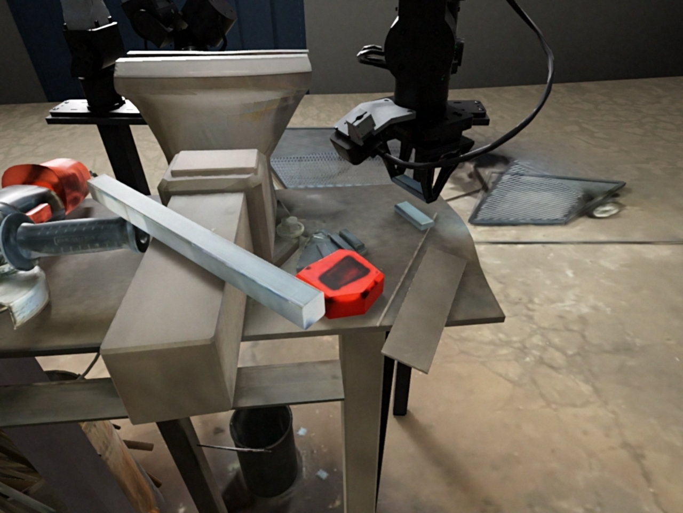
Input: How far from the camera would you say the bench vise near 219,135 is?
Output: The camera is 44.3 centimeters from the bench vise near 219,135.
Input: Is the spot at 357,147 out past 20 centimeters from the camera? Reply YES or NO.
Output: YES
Input: Estimate the camera's range to the red tape measure near 354,274.
Output: Maybe 42.5 centimeters.
